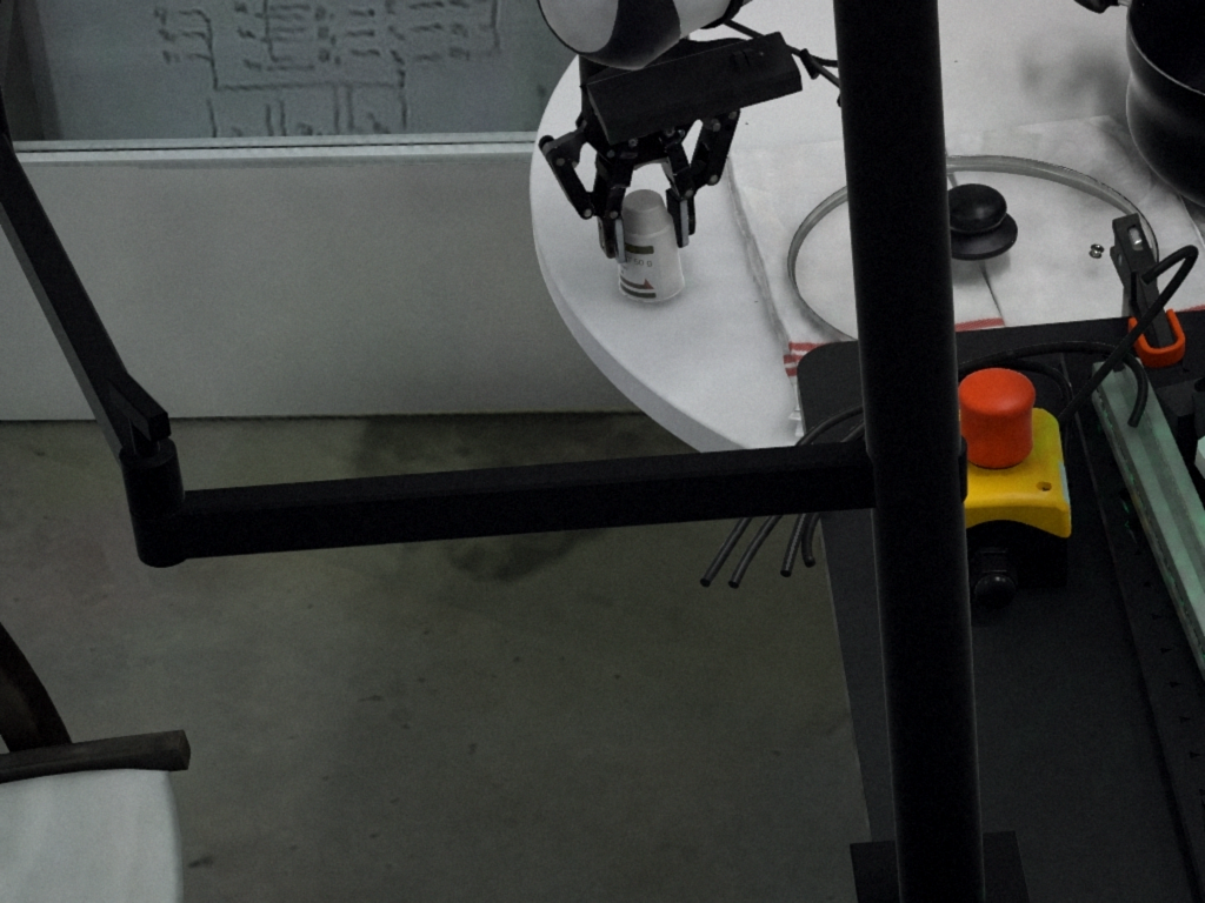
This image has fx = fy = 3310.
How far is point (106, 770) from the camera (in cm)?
233.6
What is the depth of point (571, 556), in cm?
312.2
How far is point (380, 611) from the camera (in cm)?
307.9
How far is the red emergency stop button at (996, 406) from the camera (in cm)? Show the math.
Physical span: about 4.9 cm
Edge pixels: (995, 368), (1000, 466)
Span in the image = sqrt((1000 - 995)^2 + (466 - 368)^2) = 98 px
Depth = focal length * physical span / span in the image = 3310 * 4.9 / 98 = 165.5 cm
